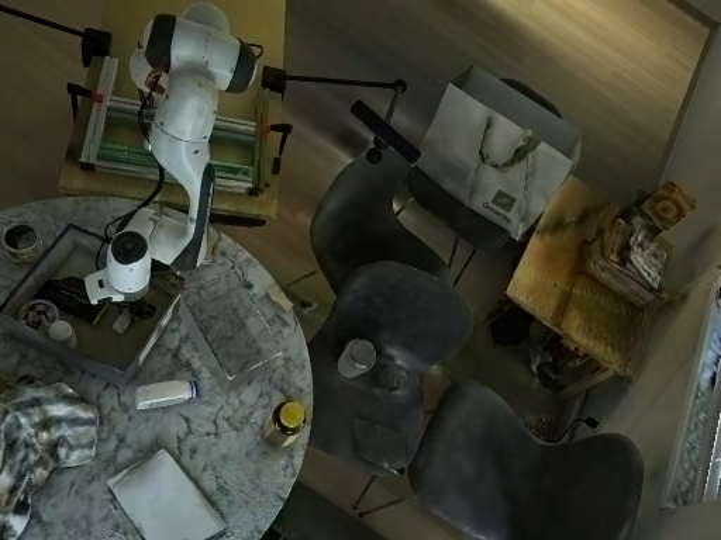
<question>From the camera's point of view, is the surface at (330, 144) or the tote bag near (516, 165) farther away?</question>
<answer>The surface at (330, 144).</answer>
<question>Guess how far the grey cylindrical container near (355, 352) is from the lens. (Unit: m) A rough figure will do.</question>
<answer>2.0 m.</answer>
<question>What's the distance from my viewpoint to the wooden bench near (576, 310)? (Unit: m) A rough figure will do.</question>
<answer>2.4 m.</answer>
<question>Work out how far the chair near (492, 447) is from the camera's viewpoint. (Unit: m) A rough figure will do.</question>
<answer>2.0 m.</answer>
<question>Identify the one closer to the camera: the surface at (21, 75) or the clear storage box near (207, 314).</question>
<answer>The clear storage box near (207, 314).</answer>
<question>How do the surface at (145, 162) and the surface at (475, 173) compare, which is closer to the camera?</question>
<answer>The surface at (145, 162).</answer>
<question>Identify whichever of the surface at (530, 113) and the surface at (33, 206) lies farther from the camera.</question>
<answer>The surface at (530, 113).</answer>
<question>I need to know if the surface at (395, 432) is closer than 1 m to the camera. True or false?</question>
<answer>False.</answer>
